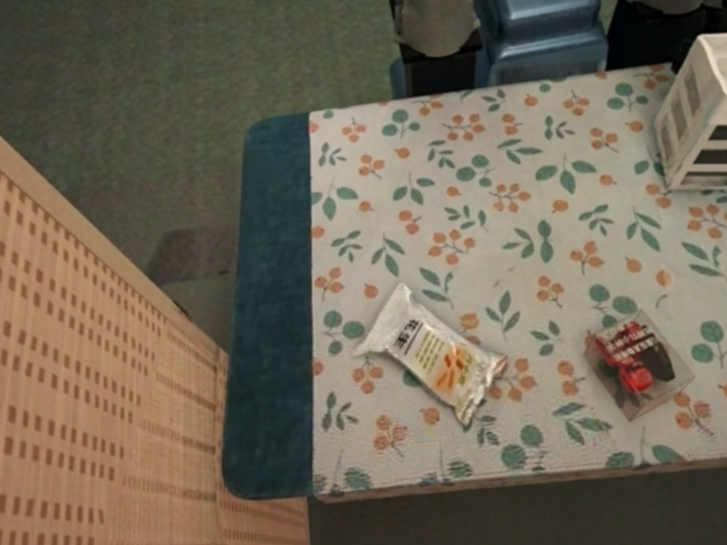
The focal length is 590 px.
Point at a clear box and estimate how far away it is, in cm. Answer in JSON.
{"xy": [642, 363], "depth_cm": 81.5}
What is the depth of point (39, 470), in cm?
50.7
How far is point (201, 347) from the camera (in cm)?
95.8
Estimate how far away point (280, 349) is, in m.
0.972
